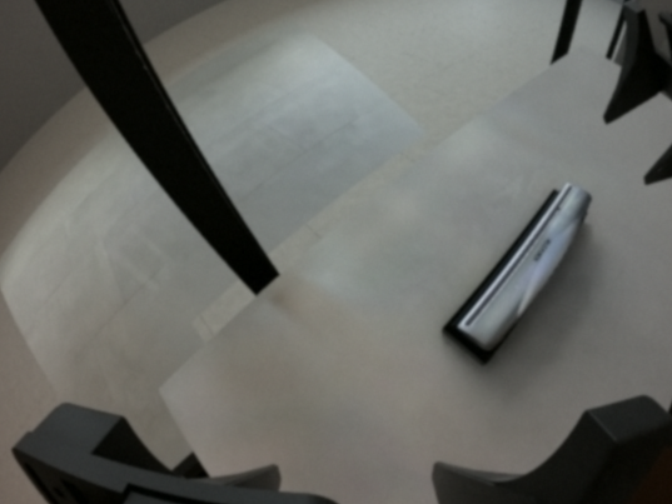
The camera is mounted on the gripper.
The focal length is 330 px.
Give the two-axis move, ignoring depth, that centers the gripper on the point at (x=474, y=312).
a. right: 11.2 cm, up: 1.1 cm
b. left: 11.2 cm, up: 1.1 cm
a
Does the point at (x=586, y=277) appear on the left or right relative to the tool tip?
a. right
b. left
a
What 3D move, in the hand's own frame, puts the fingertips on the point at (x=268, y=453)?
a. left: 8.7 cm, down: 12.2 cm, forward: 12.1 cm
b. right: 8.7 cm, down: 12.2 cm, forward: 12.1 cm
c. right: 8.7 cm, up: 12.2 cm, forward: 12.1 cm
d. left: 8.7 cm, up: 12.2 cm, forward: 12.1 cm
a
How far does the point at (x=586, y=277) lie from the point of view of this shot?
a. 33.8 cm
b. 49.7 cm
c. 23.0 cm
a
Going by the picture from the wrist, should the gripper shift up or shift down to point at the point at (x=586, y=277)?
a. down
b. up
b
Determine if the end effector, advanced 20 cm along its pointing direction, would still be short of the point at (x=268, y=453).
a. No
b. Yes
a
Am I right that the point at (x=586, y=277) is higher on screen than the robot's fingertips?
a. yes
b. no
a
